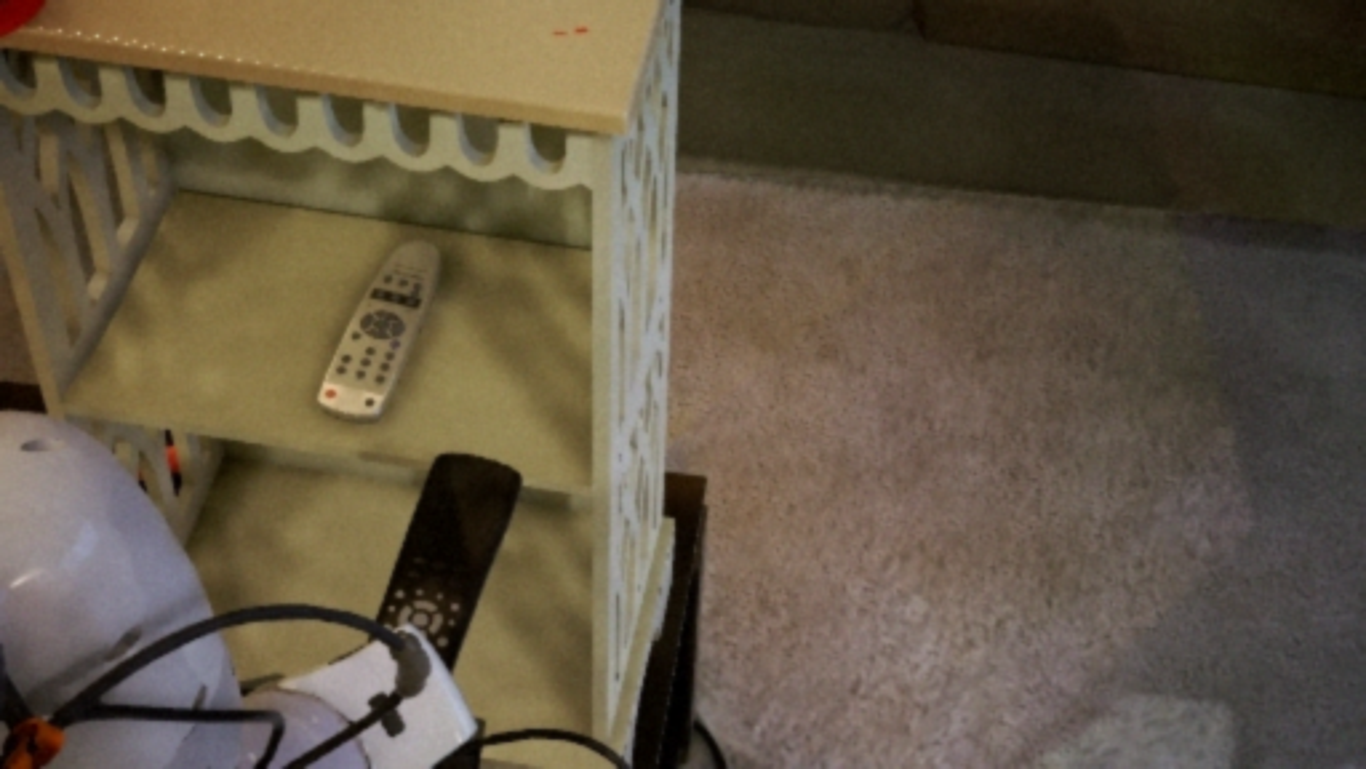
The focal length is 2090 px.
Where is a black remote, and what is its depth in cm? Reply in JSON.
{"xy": [449, 562], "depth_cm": 123.1}
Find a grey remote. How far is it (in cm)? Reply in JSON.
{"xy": [356, 377], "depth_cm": 142.8}
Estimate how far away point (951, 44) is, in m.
2.570
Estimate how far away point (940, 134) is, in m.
2.670
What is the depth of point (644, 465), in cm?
158.0
